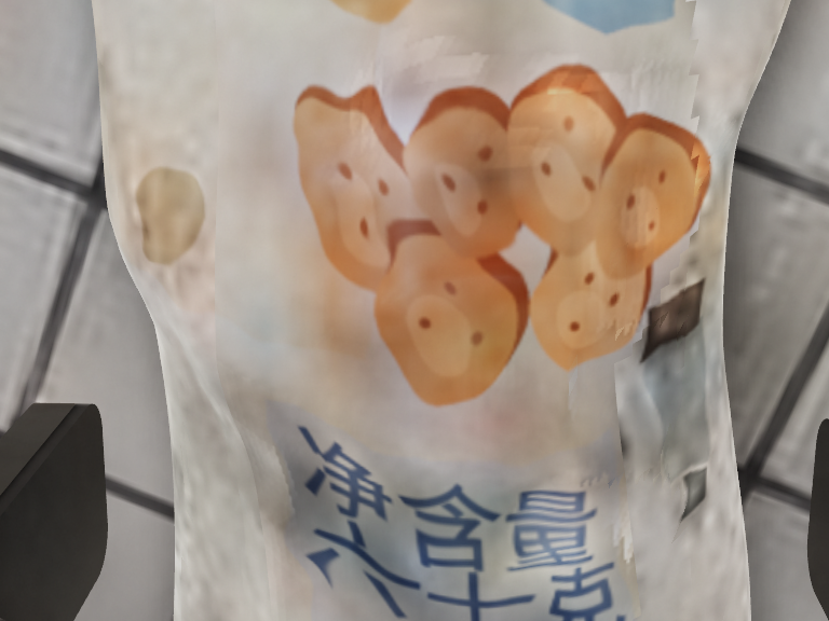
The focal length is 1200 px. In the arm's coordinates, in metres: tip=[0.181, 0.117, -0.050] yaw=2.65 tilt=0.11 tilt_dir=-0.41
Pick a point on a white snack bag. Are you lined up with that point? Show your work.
White snack bag: pixel (321, 139)
Spot straight below the gripper: (488, 348)
Error right in the picture ≈ -0.019 m
Error up in the picture ≈ 0.038 m
Picture right, in the arm's axes = (cos(yaw), sin(yaw)) = (cos(2.65), sin(2.65)) = (-0.882, 0.472)
Picture up, in the arm's axes = (-sin(yaw), cos(yaw)) = (-0.472, -0.882)
Move = error right * picture right + error up * picture up = -0.019 * (-0.882, 0.472) + 0.038 * (-0.472, -0.882) = (-0.001, -0.042) m
New position = tip + move = (0.181, 0.117) + (-0.001, -0.042) = (0.180, 0.075) m
Length of the move = sqrt((-0.001)^2 + (-0.042)^2) = 0.042 m
Lined up (within 0.02 m)? 0.042 >= 0.02, so no
